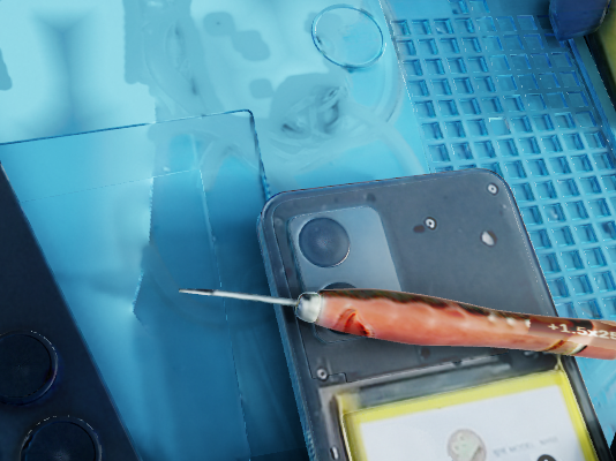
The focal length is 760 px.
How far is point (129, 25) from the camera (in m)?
0.250
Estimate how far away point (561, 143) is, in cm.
26.3
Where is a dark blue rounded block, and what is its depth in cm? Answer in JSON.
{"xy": [581, 5], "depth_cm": 27.2}
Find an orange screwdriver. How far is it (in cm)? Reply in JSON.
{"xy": [378, 311], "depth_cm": 18.1}
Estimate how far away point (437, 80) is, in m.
0.265
